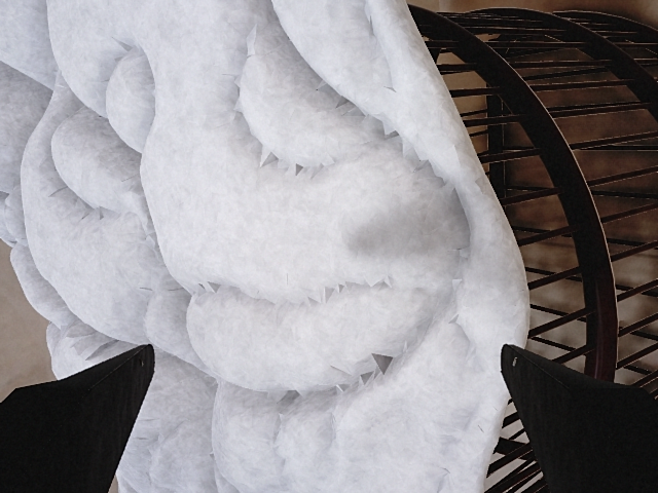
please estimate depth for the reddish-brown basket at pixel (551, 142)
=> 303mm.
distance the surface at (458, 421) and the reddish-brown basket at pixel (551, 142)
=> 178mm.
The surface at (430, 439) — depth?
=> 195mm.
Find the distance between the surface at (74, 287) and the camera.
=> 259mm.
